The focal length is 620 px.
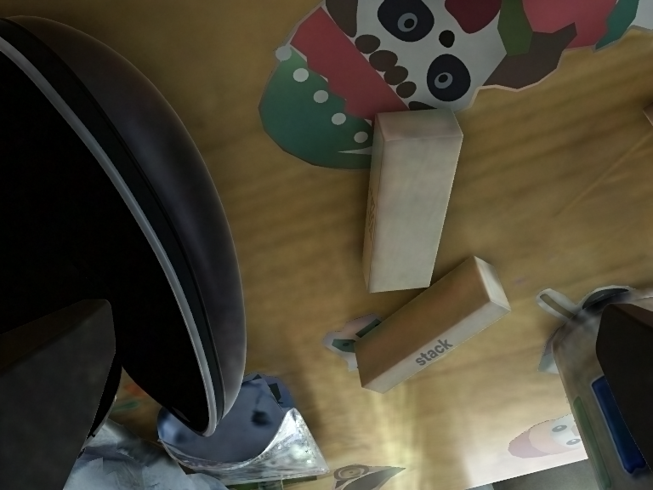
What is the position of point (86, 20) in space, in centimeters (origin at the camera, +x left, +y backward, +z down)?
(6.2, -16.0, -5.8)

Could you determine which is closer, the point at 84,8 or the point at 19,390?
the point at 19,390

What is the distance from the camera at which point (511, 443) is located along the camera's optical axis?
0.41 metres

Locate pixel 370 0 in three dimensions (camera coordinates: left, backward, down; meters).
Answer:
(-0.012, -0.166, -0.066)

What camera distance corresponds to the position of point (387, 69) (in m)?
0.18

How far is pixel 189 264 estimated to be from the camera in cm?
15.0

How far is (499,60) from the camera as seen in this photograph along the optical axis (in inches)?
7.32

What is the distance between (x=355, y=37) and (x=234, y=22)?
0.03m

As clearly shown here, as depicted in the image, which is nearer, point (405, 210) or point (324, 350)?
point (405, 210)

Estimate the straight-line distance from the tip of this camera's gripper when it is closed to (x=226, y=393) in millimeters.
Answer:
90

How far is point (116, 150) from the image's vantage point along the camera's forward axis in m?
0.14

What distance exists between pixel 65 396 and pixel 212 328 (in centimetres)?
7.5

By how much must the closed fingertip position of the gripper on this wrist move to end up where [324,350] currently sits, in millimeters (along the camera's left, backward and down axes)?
(7, -184, 35)

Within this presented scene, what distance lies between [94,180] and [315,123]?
72mm

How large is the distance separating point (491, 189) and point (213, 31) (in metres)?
0.12

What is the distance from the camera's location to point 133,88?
0.466 feet

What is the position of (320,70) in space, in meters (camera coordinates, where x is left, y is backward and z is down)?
(0.002, -0.180, -0.051)

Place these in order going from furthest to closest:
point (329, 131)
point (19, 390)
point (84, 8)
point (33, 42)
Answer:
point (329, 131), point (84, 8), point (33, 42), point (19, 390)

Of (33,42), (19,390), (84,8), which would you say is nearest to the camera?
(19,390)

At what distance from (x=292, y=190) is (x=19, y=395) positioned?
0.472ft

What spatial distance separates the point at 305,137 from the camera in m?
0.20

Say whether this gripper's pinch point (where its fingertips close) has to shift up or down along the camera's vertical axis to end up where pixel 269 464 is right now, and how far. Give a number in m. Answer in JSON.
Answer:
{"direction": "down", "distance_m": 0.105}

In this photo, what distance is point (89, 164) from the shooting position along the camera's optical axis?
0.19 m

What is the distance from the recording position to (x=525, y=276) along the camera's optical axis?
0.27 meters

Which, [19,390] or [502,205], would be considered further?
[502,205]

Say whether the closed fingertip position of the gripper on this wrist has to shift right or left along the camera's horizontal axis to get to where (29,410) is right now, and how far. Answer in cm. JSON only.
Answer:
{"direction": "left", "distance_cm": 4.4}

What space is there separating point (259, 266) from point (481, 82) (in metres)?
0.11
